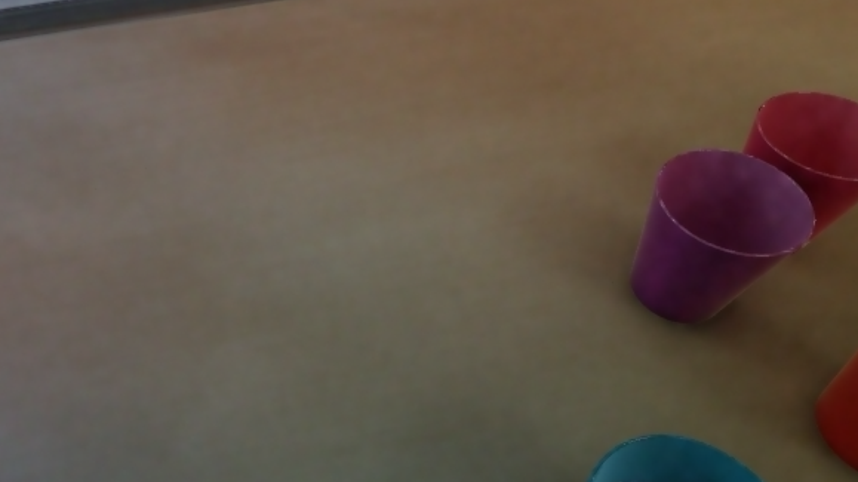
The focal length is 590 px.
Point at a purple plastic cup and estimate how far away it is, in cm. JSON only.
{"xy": [695, 257], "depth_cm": 29.6}
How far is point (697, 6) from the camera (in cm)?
56.1
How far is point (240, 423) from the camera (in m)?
0.322
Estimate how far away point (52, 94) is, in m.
0.515
